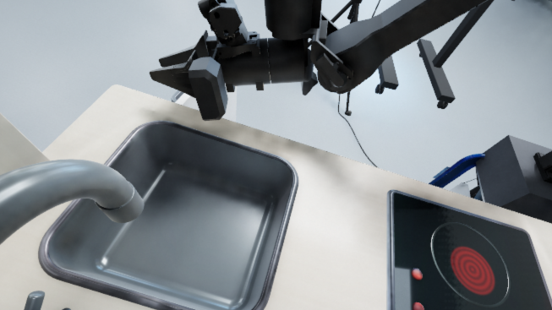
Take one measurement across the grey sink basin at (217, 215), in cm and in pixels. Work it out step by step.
True span ≈ 21.8 cm
Edge pixels: (143, 306), (197, 130)
Apparent span = √((197 - 143)² + (306 - 130)²) = 184 px
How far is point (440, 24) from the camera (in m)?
0.260
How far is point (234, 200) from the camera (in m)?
0.381
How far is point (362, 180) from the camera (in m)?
0.351
